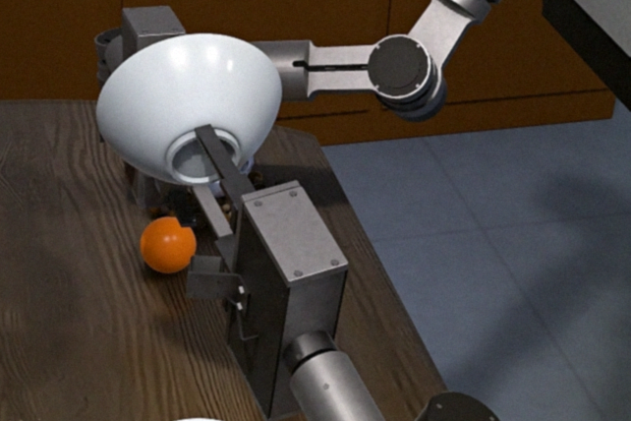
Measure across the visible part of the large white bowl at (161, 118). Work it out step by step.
Actual size ≈ 12.4 cm
Edges: (117, 68), (263, 141)
Size in pixels = sqrt((263 - 117)^2 + (141 - 68)^2) = 163 px
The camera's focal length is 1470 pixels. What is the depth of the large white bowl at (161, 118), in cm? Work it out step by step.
Depth = focal length * actual size / size in pixels = 1470 * 12.4 / 163 = 111.8 cm
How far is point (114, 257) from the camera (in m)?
1.55
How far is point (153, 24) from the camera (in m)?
1.26
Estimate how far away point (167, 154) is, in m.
1.09
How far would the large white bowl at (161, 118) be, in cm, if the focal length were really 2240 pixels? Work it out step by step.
Depth = focal length * actual size / size in pixels = 2240 * 12.4 / 163 = 170.4 cm
